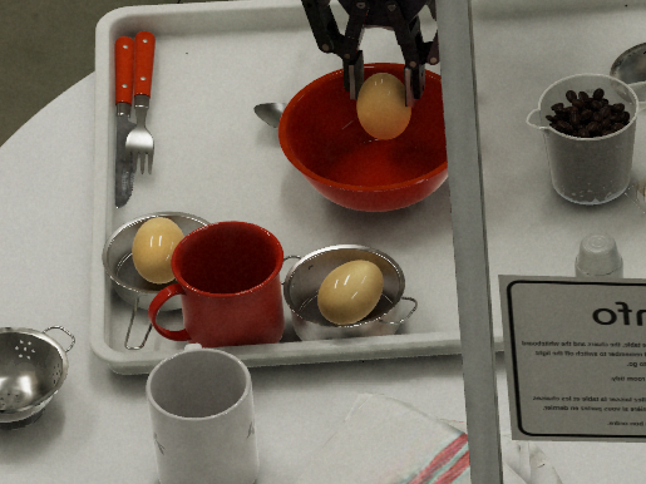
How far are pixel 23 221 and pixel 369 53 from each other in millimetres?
347

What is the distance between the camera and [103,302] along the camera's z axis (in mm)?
4229

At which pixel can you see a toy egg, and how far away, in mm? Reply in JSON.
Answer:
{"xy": [378, 97], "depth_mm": 4316}

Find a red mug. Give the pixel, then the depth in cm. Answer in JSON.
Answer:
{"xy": [231, 272], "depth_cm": 423.7}

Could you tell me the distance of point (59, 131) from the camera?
4.439 m

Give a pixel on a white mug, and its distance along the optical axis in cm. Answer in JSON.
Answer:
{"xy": [198, 448], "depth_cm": 404.4}

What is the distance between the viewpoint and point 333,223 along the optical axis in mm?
4318

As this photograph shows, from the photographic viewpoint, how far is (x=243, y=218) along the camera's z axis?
4331 mm

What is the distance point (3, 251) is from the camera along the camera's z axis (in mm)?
4329

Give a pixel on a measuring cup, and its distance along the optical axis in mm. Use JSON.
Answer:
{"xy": [586, 172], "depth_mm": 4276}

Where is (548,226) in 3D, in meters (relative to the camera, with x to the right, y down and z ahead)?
(0.186, -0.013, 4.298)

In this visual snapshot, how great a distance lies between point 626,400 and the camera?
3.350 meters

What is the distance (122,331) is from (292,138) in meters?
0.233

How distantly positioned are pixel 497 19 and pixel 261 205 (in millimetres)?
302

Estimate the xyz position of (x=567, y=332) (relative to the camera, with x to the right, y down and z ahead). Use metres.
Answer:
(0.156, 0.058, 3.315)

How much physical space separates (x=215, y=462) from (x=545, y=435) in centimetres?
71.5

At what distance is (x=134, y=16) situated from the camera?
14.767 feet

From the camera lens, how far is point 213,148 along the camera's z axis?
440.0 centimetres
